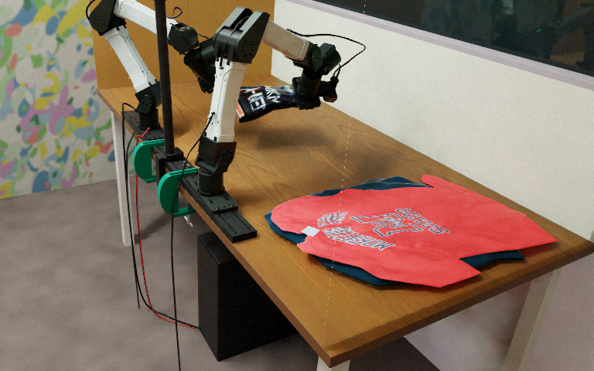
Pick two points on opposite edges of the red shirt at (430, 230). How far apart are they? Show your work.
True size ≈ 60.9 cm
Endpoints: (276, 207), (532, 246)
Size in pixels = √((532 − 276)² + (246 − 207)²) = 259 px
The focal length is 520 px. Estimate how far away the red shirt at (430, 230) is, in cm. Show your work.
Distance = focal length × true size ÷ size in pixels = 520 × 60.9 ÷ 259 = 122.3 cm
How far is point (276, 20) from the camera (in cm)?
237.2
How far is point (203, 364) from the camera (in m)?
1.806
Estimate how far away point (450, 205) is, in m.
1.355
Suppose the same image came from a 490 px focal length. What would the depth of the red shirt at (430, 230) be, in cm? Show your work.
Distance = focal length × true size ÷ size in pixels = 490 × 60.9 ÷ 259 = 115.2 cm
